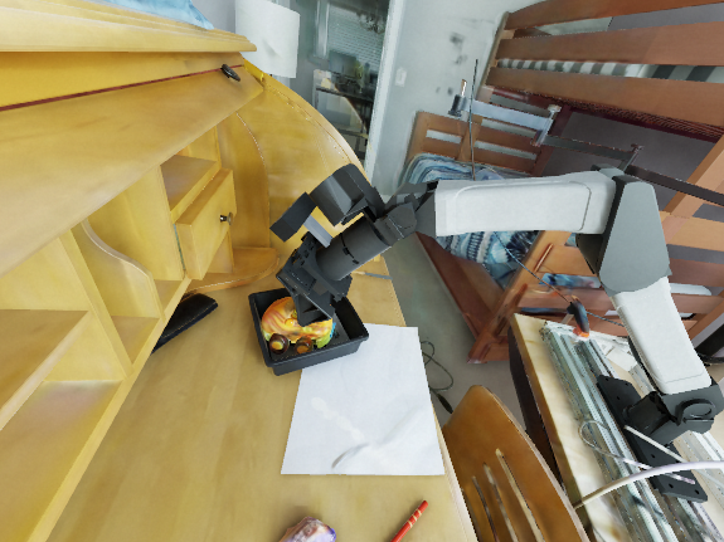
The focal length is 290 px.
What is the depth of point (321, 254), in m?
0.417
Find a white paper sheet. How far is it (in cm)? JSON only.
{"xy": [388, 425], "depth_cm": 44.0}
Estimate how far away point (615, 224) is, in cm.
29.3
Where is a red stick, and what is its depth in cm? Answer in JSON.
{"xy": [422, 508], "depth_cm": 36.2}
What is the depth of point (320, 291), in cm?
52.9
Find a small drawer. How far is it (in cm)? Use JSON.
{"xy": [218, 216], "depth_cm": 44.0}
